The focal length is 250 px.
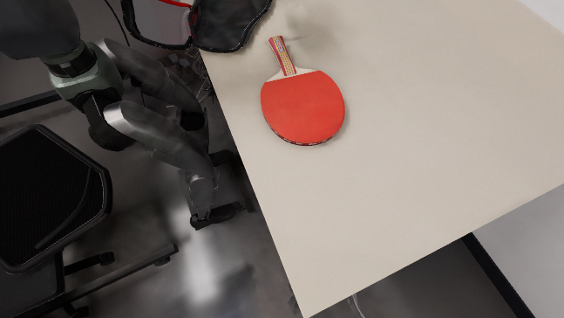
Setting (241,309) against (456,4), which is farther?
(241,309)

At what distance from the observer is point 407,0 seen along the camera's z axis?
609 mm

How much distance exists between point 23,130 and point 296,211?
93.0 centimetres

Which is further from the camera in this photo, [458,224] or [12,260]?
[12,260]

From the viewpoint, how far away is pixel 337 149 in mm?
414

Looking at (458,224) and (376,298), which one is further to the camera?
(376,298)

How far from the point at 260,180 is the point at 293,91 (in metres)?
0.18

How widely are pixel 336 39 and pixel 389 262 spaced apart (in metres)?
0.46

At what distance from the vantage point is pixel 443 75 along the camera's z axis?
49.0 cm

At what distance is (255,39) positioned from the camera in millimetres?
545

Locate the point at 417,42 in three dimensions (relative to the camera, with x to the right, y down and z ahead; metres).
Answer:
(0.303, -0.257, 0.537)

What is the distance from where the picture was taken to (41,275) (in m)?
0.63

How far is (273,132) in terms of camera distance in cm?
43.3

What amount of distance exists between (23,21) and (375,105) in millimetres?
585

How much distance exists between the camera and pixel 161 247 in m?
1.10

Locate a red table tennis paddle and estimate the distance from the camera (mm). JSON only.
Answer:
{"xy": [304, 95], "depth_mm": 450}

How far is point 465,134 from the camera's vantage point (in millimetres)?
424

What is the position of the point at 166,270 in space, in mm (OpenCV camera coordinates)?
(-481, 467, 1053)
